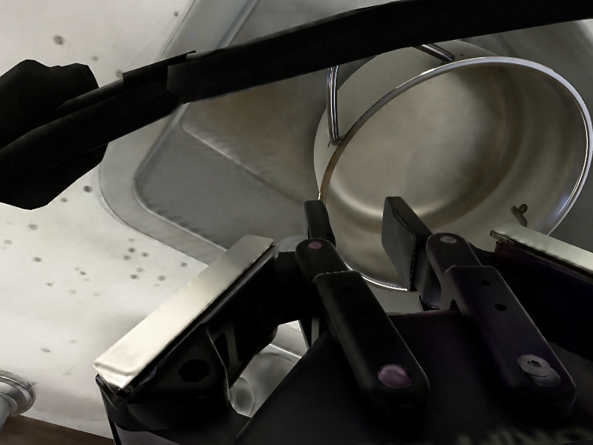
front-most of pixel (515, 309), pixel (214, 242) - Pixel (515, 309)
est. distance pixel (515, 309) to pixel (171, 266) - 16 centimetres
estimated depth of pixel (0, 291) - 20 centimetres
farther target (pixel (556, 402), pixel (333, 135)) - Pixel (333, 135)
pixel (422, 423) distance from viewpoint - 7 centimetres
